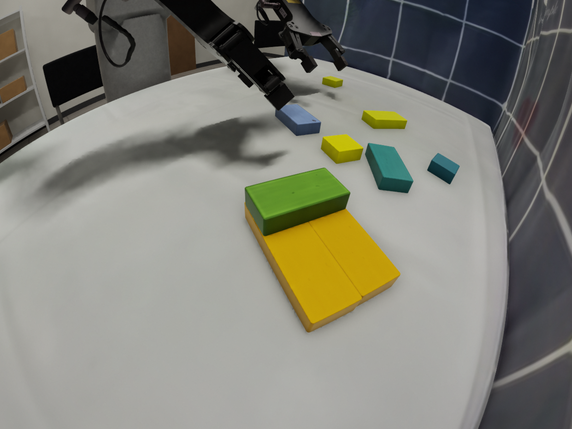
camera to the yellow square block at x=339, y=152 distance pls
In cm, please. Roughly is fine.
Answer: 22 centimeters.
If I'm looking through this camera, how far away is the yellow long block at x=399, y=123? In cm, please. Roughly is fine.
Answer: 31 centimeters.
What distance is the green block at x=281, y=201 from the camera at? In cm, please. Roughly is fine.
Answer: 14 centimeters.
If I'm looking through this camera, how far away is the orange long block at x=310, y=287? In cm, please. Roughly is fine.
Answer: 12 centimeters.
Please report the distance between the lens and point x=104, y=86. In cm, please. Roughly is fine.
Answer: 41 centimeters.
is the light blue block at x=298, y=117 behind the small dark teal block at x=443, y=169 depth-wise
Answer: Yes.
